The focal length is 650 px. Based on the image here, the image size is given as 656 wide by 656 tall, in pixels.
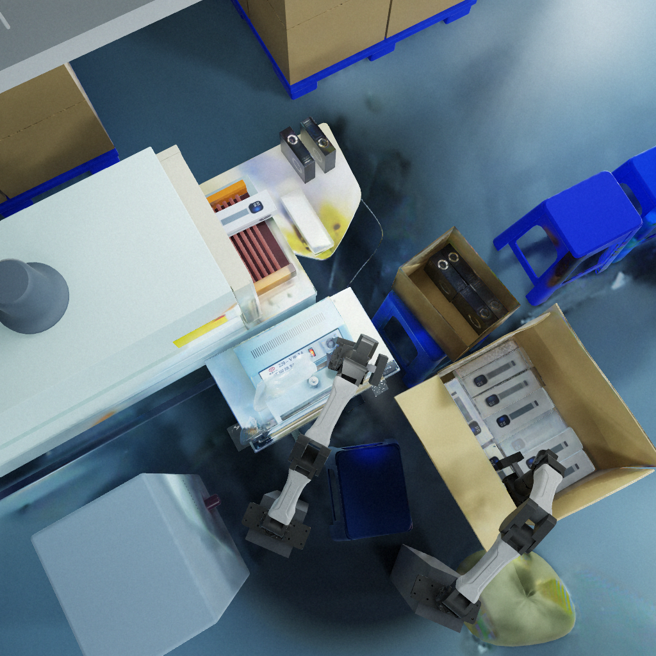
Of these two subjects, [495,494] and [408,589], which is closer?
[495,494]

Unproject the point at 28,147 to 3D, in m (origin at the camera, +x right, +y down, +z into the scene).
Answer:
(-1.166, -0.702, 2.520)

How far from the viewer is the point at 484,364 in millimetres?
2239

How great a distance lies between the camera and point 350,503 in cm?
220.7

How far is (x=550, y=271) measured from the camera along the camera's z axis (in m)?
2.56

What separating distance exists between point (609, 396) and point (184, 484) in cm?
139.1

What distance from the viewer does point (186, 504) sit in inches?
80.95

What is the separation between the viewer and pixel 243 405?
2.00 m

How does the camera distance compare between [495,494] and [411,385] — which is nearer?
[495,494]

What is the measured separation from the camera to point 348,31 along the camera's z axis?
2751 millimetres

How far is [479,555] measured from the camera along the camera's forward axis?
2.55 metres

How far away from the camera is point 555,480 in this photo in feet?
5.94

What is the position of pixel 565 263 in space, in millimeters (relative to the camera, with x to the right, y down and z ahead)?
(897, -243, 2445)

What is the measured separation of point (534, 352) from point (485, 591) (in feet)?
3.12

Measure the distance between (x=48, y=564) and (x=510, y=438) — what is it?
1.48 meters

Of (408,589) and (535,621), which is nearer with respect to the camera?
(408,589)

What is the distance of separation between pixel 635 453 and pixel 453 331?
639 millimetres
